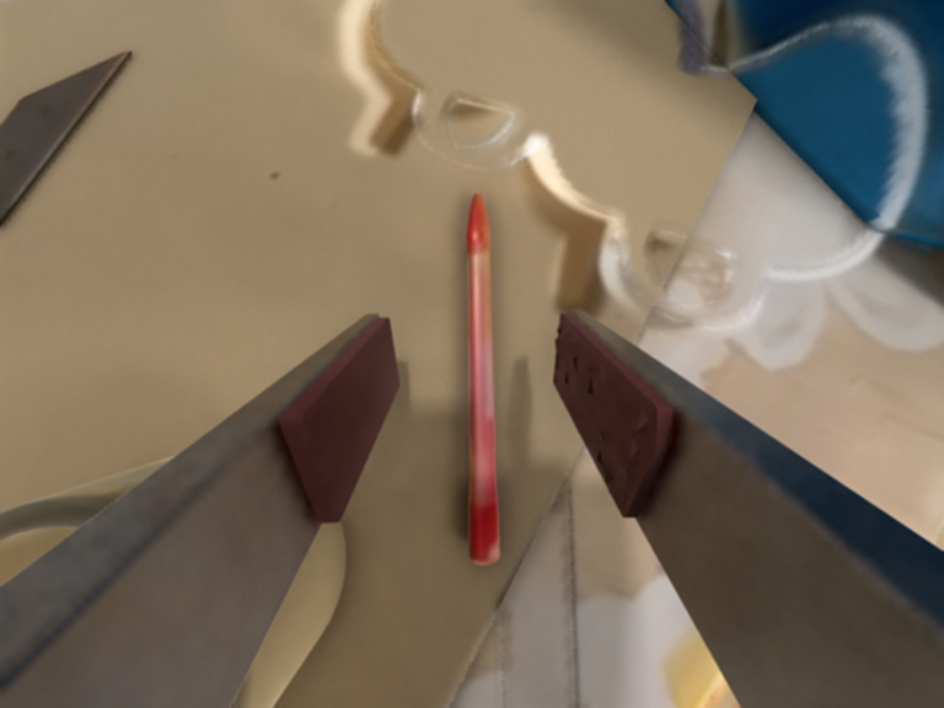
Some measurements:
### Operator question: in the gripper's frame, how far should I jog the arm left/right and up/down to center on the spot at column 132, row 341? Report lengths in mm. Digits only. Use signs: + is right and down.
[-150, 14]

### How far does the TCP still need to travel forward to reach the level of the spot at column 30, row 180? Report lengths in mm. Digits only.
78

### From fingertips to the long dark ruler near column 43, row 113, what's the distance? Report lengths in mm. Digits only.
235

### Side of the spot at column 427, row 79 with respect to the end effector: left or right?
left

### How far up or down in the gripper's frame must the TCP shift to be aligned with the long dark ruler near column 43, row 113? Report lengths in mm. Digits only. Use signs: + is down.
-79

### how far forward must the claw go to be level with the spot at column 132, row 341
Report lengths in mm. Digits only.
43

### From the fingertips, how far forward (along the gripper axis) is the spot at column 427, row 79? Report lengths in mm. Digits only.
105

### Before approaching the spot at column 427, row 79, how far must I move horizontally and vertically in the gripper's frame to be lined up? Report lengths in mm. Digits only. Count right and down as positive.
[-22, -95]

